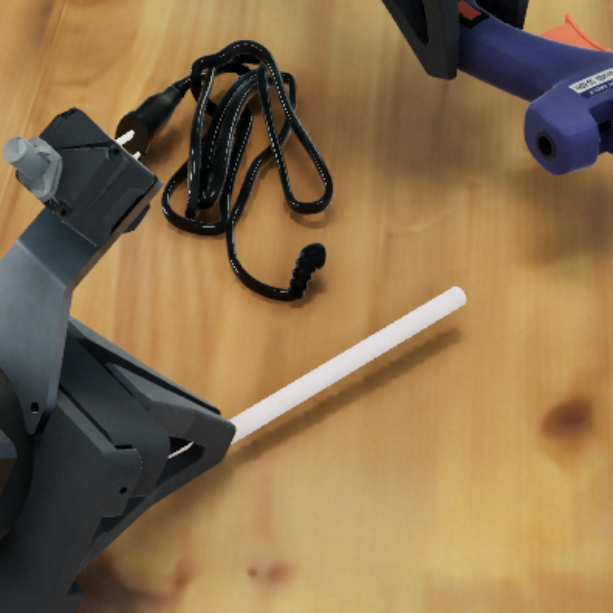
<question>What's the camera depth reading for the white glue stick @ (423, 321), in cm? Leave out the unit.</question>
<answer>63.4</answer>
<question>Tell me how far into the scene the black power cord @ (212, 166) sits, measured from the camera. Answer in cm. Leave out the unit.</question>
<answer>71.6</answer>
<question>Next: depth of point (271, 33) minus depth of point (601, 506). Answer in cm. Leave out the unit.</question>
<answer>19.3</answer>
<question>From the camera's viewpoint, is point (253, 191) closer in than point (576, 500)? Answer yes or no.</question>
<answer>no</answer>
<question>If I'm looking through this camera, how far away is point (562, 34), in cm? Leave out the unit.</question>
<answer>68.5</answer>
